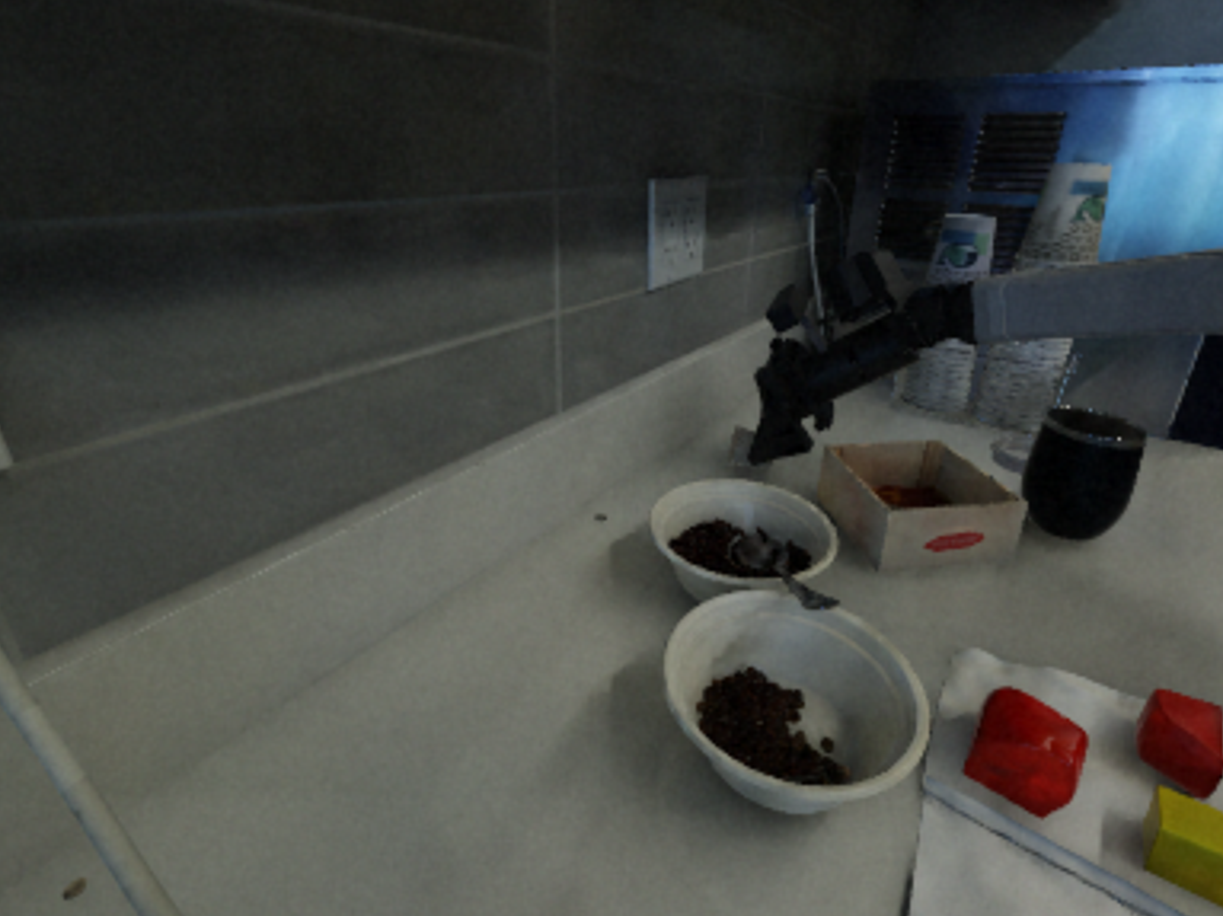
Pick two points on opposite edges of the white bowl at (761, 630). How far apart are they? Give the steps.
Real size ≈ 15.0 cm
Edge pixels: (699, 603), (884, 788)
Apparent size = sqrt((884 - 699)^2 + (788 - 603)^2) = 262 px
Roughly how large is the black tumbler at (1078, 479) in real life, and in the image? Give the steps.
Real size ≈ 13.1 cm
Edge pixels: (1059, 535), (1101, 412)
Apparent size = sqrt((1101 - 1059)^2 + (535 - 412)^2) = 130 px
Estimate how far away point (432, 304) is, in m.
0.457
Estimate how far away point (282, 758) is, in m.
0.377
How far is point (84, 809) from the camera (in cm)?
21.6
